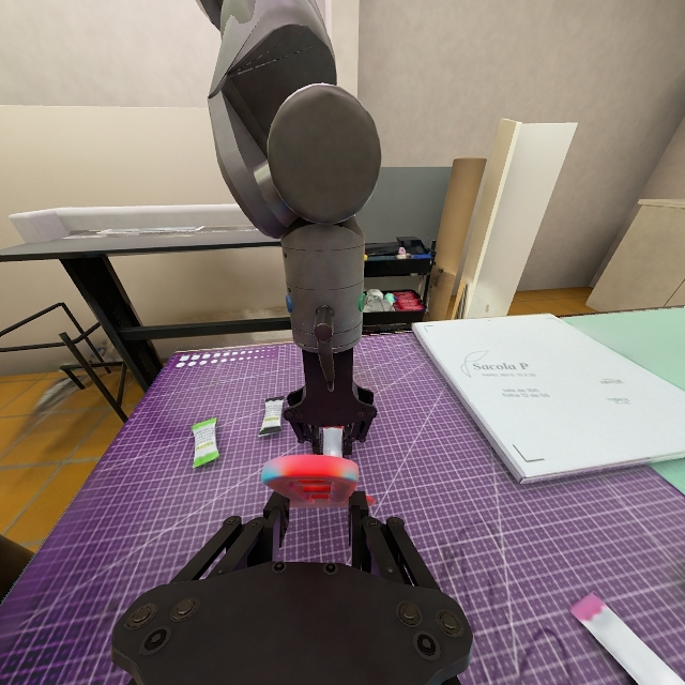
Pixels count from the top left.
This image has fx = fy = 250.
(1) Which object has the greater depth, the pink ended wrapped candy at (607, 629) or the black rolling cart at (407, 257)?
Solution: black rolling cart
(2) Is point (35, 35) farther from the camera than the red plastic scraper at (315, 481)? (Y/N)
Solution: Y
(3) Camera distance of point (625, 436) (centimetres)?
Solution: 28.2
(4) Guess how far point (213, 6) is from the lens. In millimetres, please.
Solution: 190
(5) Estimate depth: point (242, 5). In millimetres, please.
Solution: 138
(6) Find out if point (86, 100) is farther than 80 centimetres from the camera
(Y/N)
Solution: Y
